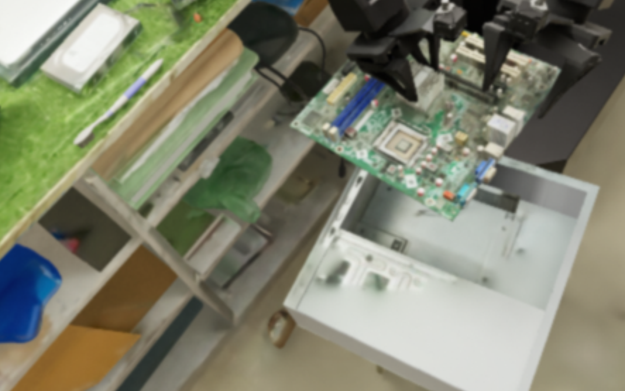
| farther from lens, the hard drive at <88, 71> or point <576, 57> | the hard drive at <88, 71> |
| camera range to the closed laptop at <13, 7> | 894 millimetres |
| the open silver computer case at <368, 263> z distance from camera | 873 millimetres |
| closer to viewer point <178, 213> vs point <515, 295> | point <515, 295> |
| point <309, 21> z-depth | 1118 millimetres |
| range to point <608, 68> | 1309 millimetres |
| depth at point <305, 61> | 1387 millimetres |
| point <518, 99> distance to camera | 705 millimetres |
